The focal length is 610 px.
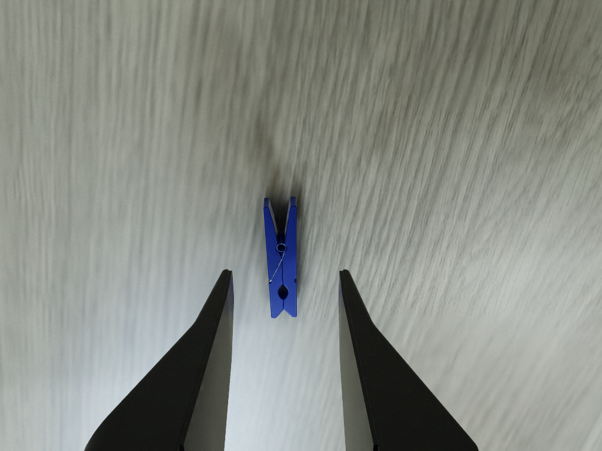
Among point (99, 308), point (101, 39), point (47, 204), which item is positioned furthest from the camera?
point (99, 308)

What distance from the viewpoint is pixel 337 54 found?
7.27 inches

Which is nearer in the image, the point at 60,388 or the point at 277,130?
the point at 277,130

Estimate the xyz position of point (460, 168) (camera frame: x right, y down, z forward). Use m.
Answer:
(0.053, -0.019, 0.203)

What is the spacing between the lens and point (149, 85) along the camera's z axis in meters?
0.187

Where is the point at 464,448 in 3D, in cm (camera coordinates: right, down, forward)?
(3.4, 4.7, 12.8)

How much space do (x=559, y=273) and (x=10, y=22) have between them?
0.201 metres

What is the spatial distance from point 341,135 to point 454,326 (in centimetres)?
9.0

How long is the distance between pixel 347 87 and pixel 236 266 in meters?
0.075

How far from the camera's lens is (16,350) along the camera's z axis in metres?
0.233

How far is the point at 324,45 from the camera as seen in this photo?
18.3 cm

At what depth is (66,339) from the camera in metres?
0.231

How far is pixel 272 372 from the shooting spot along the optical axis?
0.242m

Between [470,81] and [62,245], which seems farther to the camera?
[62,245]

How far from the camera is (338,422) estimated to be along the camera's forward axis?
256mm

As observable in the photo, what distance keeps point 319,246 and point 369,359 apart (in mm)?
70

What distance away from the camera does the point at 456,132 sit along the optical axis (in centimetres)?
19.8

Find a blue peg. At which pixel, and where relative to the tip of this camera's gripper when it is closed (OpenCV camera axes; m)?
(280, 273), offset (-0.002, -0.002, 0.017)
